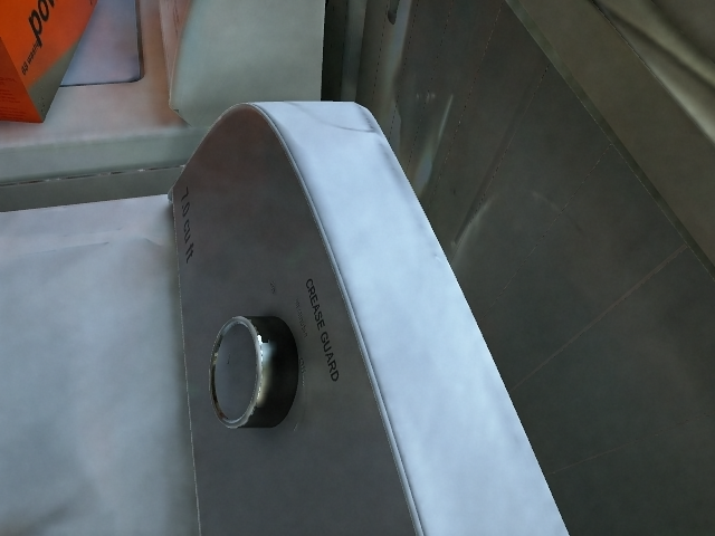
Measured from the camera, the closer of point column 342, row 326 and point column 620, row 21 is point column 342, row 326.
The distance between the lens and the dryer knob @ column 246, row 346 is 21 cm.
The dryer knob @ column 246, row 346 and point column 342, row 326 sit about 5 cm from each other.
